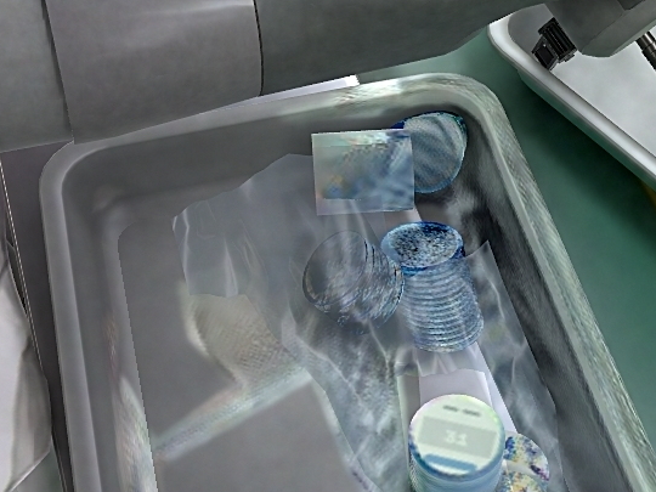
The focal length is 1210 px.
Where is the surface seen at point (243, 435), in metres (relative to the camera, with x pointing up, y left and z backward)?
(-0.101, 0.045, -0.653)

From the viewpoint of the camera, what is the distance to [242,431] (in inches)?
25.74

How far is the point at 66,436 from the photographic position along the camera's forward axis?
25.98 inches

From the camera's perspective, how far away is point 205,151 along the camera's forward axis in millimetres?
737

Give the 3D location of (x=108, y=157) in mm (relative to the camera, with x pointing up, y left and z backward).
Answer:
(52, 128, -725)

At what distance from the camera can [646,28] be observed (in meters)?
0.56

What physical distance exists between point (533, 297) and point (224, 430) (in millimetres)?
186

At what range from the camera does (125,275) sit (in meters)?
0.72

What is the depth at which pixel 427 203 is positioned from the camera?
74.6 centimetres

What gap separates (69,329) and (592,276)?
1.033 ft

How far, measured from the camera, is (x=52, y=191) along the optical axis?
2.296ft

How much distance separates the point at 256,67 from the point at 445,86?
0.839 feet

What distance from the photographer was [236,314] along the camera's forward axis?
2.298 feet

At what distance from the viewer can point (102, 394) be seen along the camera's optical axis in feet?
2.10

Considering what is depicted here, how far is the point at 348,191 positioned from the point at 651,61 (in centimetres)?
18.8

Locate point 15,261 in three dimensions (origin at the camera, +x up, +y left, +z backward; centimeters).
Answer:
(-1.7, 32.6, -129.6)
